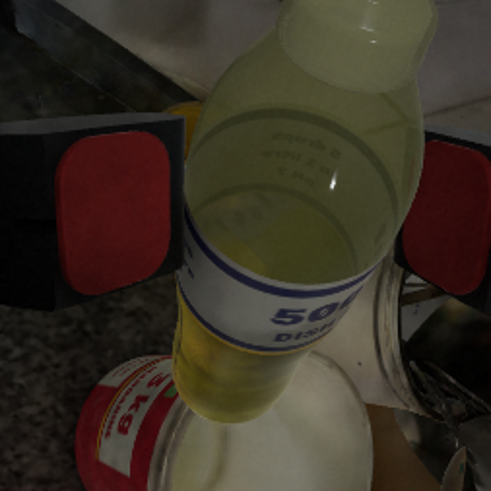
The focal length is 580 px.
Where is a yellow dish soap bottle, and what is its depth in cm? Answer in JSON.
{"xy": [334, 204], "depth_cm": 11.2}
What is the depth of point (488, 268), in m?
0.123
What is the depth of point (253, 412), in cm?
25.4
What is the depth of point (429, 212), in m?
0.136
